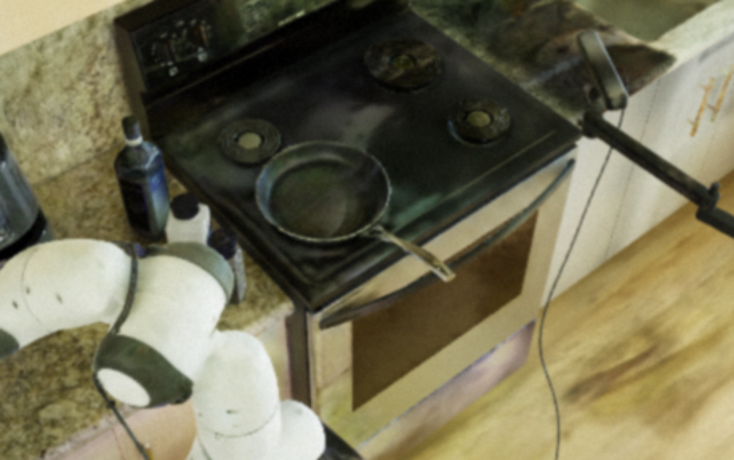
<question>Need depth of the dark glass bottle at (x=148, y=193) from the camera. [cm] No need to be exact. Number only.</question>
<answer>194</answer>
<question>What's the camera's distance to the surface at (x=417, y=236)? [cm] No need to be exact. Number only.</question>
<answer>202</answer>
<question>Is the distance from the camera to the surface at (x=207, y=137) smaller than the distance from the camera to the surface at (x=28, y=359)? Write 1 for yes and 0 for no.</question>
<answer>0</answer>
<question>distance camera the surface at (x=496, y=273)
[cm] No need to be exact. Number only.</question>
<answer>238</answer>
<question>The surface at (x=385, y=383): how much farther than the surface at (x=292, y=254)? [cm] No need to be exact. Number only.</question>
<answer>36</answer>
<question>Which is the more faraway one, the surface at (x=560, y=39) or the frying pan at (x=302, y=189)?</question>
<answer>surface at (x=560, y=39)</answer>
